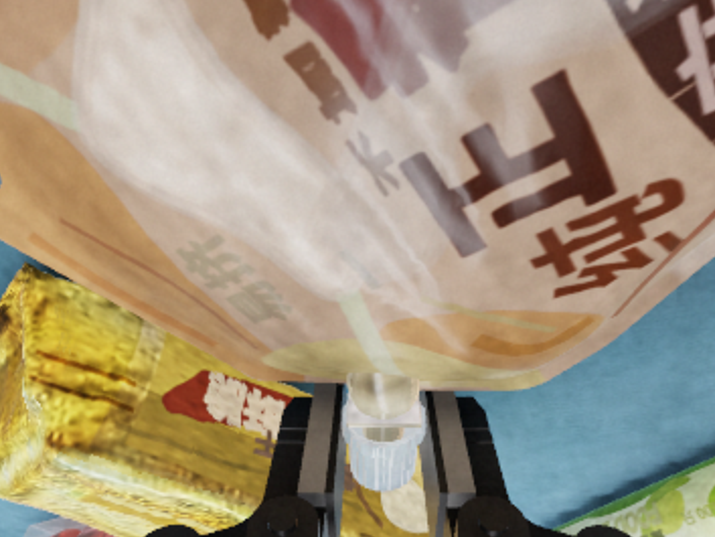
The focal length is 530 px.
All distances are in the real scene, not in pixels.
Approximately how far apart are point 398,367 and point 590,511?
0.748 ft

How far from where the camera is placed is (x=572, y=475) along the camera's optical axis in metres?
0.234

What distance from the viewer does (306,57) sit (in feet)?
0.211

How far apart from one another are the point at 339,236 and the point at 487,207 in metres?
0.021

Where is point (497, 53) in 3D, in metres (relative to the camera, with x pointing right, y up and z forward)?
(0.015, 0.022, 0.060)

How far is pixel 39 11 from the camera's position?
7.0cm

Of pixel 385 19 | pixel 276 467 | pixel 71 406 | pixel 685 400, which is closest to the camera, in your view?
pixel 385 19

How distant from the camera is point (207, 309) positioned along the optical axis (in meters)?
0.093

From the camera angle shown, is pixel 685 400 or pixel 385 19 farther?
pixel 685 400

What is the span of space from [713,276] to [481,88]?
0.124m

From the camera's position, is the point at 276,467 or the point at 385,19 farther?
the point at 276,467

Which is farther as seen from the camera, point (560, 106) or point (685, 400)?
point (685, 400)

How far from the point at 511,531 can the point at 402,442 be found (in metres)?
0.031

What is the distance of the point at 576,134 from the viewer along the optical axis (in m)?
0.064

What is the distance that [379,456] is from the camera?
0.109 metres

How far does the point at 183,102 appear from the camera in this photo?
0.228ft

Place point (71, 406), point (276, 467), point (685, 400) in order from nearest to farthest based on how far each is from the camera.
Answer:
1. point (276, 467)
2. point (71, 406)
3. point (685, 400)

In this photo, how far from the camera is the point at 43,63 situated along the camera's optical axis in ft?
0.237

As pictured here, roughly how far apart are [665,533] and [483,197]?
0.718ft

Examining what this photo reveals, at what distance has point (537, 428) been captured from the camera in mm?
206

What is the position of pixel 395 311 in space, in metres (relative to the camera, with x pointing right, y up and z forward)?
(0.006, -0.007, 0.086)

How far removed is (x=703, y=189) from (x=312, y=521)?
0.076 m

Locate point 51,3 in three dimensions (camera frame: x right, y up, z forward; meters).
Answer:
(-0.036, 0.031, 0.069)
